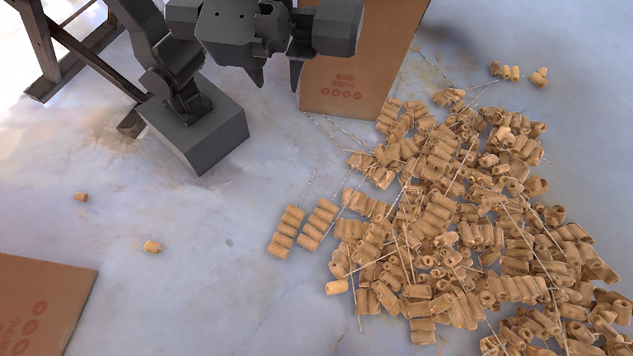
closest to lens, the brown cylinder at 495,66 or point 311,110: Point 311,110.
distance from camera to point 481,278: 0.512 m.
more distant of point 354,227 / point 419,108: Point 419,108.
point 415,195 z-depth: 0.559 m.
